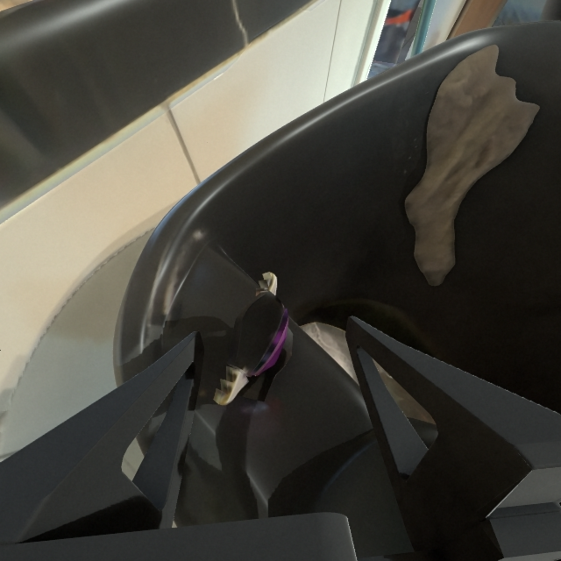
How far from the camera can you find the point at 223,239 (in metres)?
0.204

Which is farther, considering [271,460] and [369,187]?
[369,187]

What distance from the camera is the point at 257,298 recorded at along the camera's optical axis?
0.311 feet

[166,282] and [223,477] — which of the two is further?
[166,282]

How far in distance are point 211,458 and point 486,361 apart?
39.0 cm

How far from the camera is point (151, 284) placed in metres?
0.142

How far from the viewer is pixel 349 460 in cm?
11.7

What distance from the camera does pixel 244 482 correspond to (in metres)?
0.124

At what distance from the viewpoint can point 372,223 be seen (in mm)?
329

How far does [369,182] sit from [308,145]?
0.387 ft

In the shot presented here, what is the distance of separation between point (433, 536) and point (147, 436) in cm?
12.3

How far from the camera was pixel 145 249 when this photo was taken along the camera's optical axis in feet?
0.498

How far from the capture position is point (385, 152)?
278 mm

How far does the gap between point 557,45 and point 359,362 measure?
1.326ft

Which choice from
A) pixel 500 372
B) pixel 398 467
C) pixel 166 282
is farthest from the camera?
pixel 500 372

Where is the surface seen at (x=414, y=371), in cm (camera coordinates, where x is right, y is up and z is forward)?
(3.9, -2.7, 6.5)

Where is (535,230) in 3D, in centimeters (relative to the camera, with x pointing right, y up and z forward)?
(30.6, 6.1, 26.4)
